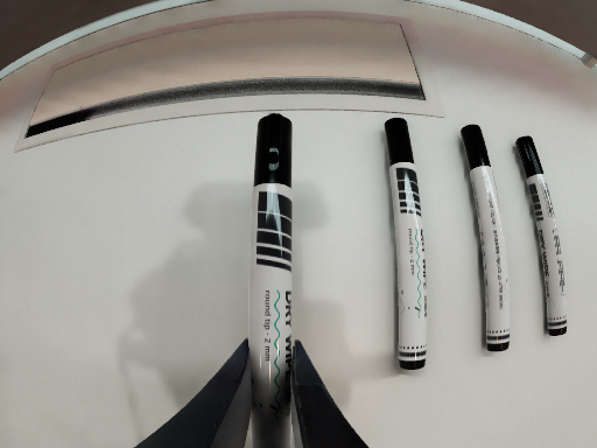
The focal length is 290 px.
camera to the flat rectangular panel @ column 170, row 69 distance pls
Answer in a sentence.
The range from the camera to the flat rectangular panel @ column 170, row 69 is 19.2 centimeters.
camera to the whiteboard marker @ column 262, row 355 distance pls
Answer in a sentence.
The range from the camera to the whiteboard marker @ column 262, row 355 is 8.8 centimeters.
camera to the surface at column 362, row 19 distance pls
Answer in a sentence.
The range from the camera to the surface at column 362, row 19 is 20.3 centimeters.
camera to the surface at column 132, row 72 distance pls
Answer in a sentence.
The range from the camera to the surface at column 132, row 72 is 19.4 centimeters.
